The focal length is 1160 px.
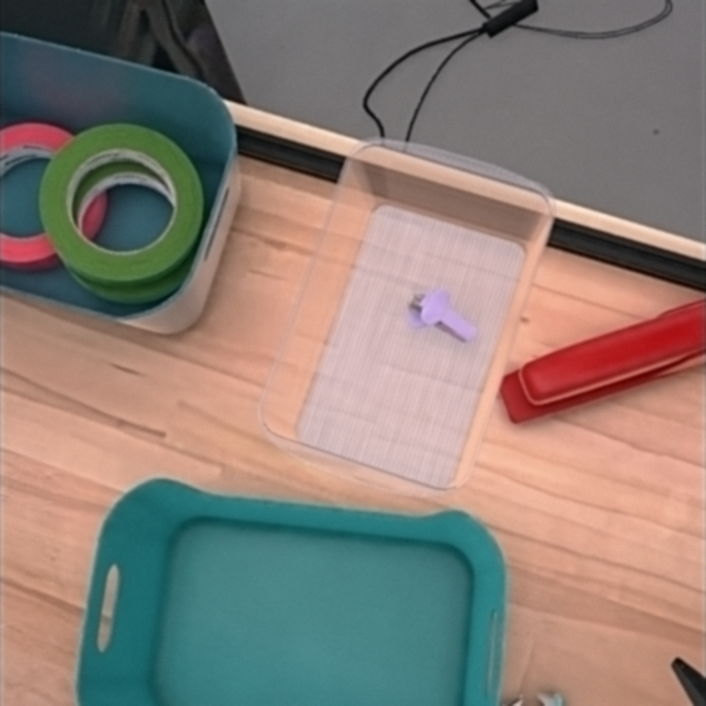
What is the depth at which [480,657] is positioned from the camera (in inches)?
31.68

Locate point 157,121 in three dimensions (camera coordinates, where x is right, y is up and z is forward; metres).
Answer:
(-0.156, 0.184, 0.922)

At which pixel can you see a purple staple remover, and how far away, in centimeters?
[443, 315], 88.3 centimeters

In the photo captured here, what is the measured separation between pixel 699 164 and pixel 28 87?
1.193 m

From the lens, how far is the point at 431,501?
2.914 ft

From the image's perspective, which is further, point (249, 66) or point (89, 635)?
point (249, 66)

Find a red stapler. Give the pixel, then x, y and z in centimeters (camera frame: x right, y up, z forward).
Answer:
(573, 366), at (16.0, -1.0, 84.0)

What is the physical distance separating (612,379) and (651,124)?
1.093m

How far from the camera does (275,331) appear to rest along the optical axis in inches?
36.54

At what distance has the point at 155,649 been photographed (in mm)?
876

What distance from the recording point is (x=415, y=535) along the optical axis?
861mm

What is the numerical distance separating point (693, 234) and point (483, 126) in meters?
0.371

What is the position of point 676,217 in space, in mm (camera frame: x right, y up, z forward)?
(502, 211, 1796)

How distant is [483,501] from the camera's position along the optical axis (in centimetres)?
88.5

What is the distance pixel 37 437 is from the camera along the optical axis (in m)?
0.926

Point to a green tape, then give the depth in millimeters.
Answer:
(138, 175), 920 millimeters

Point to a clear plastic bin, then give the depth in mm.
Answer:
(387,390), 907 mm

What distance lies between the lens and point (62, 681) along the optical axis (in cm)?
88.2

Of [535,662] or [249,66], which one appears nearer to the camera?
[535,662]

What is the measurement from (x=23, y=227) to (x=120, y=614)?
1.123 feet

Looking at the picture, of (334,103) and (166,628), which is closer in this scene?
(166,628)
